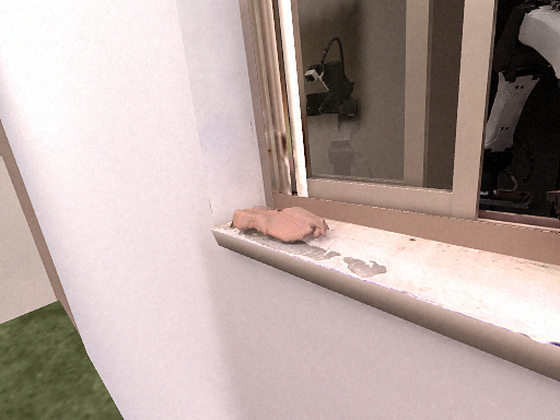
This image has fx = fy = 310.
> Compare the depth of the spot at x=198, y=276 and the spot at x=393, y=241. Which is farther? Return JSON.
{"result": "spot at x=198, y=276"}
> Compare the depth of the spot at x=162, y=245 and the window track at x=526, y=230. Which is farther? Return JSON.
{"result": "spot at x=162, y=245"}
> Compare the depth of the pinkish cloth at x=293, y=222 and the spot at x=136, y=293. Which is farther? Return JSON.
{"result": "spot at x=136, y=293"}
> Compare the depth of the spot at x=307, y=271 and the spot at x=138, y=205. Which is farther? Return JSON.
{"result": "spot at x=138, y=205"}
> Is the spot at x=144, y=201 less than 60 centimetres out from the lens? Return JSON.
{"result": false}
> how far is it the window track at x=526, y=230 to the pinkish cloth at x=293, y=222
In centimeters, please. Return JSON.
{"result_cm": 42.8}
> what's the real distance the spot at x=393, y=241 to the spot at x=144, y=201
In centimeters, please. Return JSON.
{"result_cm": 101.3}
